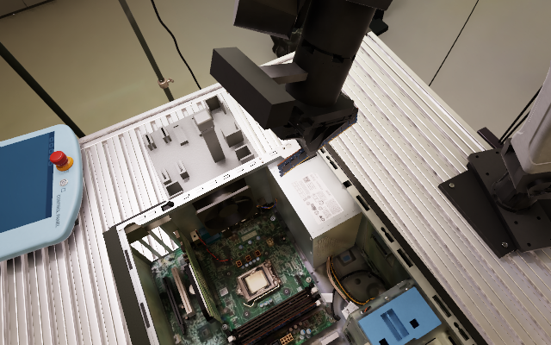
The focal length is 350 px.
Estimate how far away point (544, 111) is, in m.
0.42
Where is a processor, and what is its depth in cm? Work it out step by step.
Pixel: (256, 283)
Endpoints: (246, 287), (265, 277)
Apparent span = √((265 - 246)² + (287 - 277)²) = 21 px
True span ≈ 3.7 cm
Depth = focal length × true span / apparent span = 350 × 3.7 / 21 = 61.7 cm
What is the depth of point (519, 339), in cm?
54.0
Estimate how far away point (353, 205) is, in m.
0.51
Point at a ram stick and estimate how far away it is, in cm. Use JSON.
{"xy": [300, 157], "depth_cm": 44.9}
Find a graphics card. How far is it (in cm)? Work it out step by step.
Pixel: (195, 273)
Endpoints: (176, 229), (214, 322)
Apparent span = √((214 - 176)² + (322 - 229)²) = 100 px
True span ≈ 16.4 cm
Depth = focal length × true span / apparent span = 350 × 16.4 / 100 = 57.4 cm
